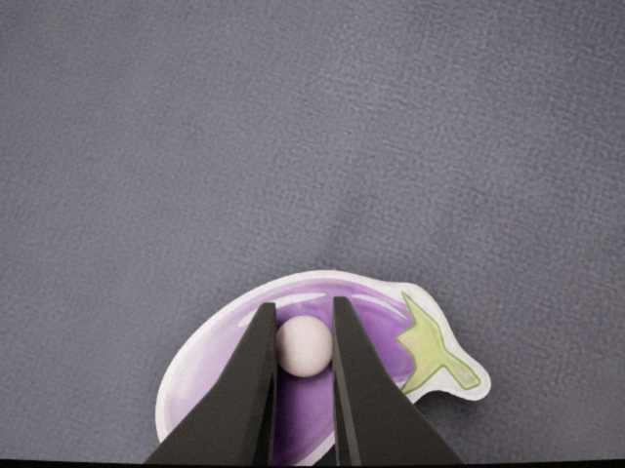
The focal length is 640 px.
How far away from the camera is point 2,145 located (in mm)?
206

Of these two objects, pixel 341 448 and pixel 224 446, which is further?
pixel 341 448

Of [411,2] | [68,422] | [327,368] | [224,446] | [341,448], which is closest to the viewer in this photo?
[224,446]

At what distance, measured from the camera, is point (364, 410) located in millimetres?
96

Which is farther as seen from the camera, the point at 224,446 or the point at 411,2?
the point at 411,2

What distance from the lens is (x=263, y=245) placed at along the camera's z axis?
0.197 m

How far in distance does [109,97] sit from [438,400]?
14.1 centimetres

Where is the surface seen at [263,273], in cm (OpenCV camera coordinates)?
(-1.5, 1.2, 19.5)

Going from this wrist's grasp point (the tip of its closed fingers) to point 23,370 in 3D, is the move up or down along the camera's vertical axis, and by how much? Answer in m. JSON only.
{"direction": "down", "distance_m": 0.022}

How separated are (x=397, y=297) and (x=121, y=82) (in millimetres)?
120

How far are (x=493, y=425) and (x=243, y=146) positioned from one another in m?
0.113

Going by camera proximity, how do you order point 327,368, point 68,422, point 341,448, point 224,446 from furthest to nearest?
point 68,422, point 327,368, point 341,448, point 224,446

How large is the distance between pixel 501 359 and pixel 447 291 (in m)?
0.025

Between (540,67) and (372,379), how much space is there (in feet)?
0.467

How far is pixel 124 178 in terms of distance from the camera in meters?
0.202

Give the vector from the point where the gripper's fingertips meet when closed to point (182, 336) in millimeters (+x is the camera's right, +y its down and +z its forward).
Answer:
(-37, 12, 49)

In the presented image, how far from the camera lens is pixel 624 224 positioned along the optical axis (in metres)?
0.194

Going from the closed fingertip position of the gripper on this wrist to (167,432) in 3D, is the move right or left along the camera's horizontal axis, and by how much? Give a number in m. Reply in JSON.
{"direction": "left", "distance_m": 0.031}

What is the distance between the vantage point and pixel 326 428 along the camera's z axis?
0.147 m

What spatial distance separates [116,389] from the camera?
0.620ft

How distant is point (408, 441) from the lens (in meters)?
0.090

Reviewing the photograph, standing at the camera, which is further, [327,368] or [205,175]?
[205,175]

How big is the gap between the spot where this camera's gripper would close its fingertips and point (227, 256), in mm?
60

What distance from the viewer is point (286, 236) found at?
19.7cm

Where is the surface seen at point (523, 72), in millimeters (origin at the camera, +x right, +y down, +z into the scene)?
(68, -52, 205)

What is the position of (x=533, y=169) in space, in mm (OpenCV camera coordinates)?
(69, -20, 199)
